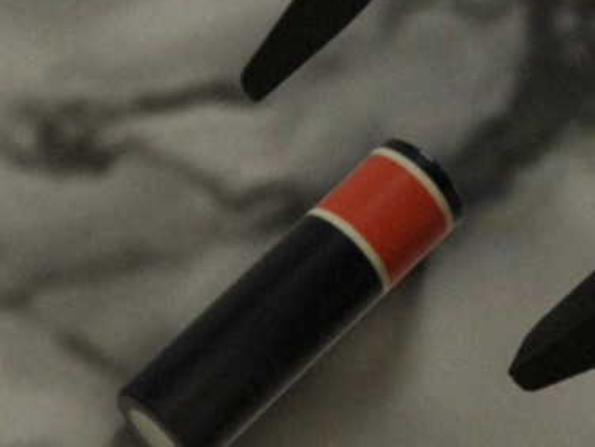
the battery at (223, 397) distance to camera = 36 cm
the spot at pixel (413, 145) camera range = 38 cm
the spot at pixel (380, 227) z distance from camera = 37 cm
